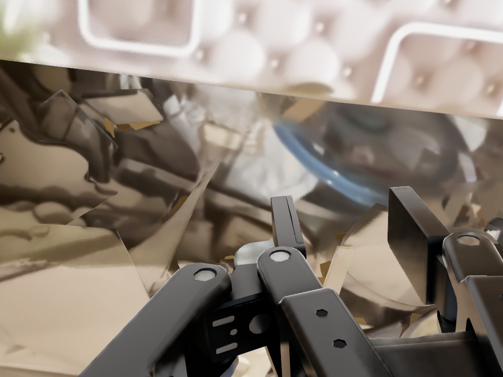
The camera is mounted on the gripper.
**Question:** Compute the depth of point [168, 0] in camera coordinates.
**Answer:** 335 mm

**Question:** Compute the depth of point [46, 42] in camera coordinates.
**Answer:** 350 mm

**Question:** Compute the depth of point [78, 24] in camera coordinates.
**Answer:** 343 mm

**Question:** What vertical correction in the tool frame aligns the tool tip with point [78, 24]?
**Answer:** Up by 46 mm

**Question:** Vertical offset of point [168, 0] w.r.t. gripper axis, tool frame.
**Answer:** Up by 61 mm

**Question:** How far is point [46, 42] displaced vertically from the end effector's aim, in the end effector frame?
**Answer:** Up by 33 mm

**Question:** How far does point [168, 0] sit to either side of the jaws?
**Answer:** Left by 78 mm

